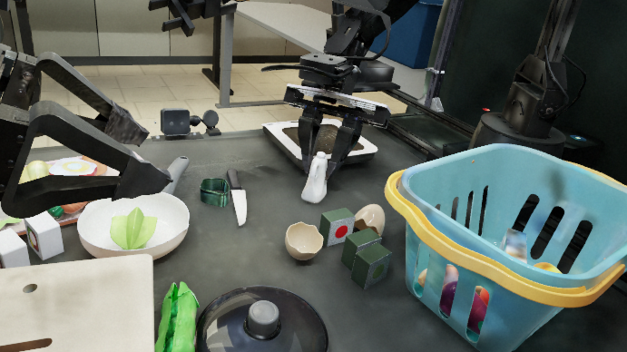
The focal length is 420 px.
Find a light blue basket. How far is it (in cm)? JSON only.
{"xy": [510, 180], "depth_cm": 53.0}
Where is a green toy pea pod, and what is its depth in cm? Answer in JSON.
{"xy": [181, 348], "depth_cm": 32.9}
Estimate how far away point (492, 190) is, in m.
0.53
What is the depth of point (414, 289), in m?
0.44
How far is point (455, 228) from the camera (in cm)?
34.5
